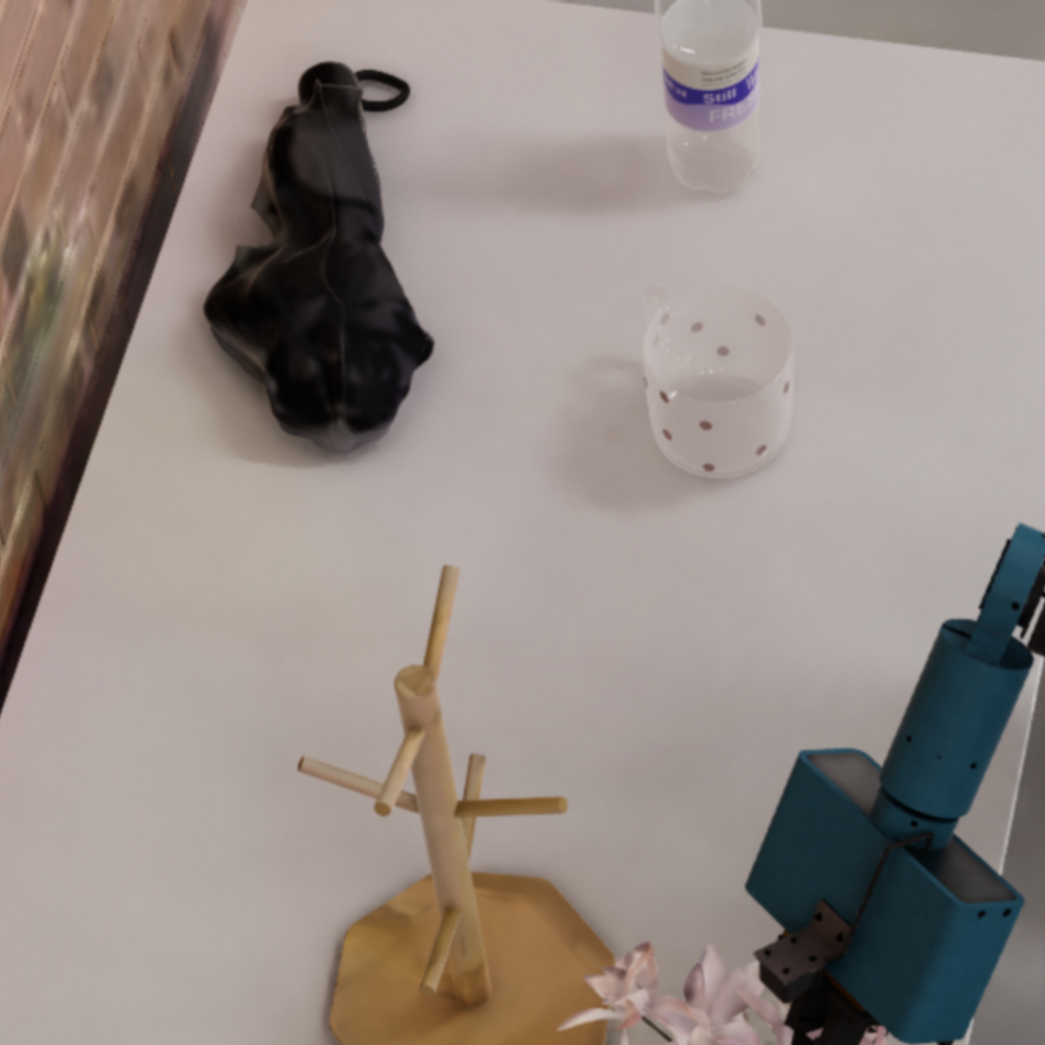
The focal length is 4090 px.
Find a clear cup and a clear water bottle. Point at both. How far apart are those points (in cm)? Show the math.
Clear cup: at (710, 400), depth: about 254.7 cm
Clear water bottle: at (730, 117), depth: about 256.8 cm
Difference in the image plane: about 18.0 cm
Depth difference = 256.8 - 254.7 = 2.1 cm
Total distance = sqrt(difference in the image plane^2 + depth difference^2) = sqrt(18.0^2 + 2.1^2) = 18.1 cm
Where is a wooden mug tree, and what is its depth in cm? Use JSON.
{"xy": [471, 951], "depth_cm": 228.3}
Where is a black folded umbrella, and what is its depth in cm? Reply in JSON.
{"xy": [314, 267], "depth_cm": 255.6}
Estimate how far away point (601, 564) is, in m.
2.498
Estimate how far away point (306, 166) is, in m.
2.609
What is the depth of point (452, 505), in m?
2.535
